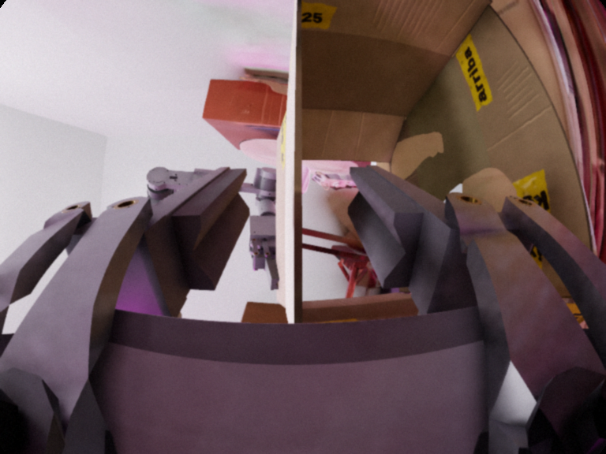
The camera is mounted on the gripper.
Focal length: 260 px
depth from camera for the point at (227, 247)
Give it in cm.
7.8 cm
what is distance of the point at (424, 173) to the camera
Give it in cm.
35.5 cm
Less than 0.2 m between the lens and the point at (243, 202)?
yes
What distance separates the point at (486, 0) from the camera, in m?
0.146 m
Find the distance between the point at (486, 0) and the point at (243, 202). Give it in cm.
32.3 cm
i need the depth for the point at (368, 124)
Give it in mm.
410 mm
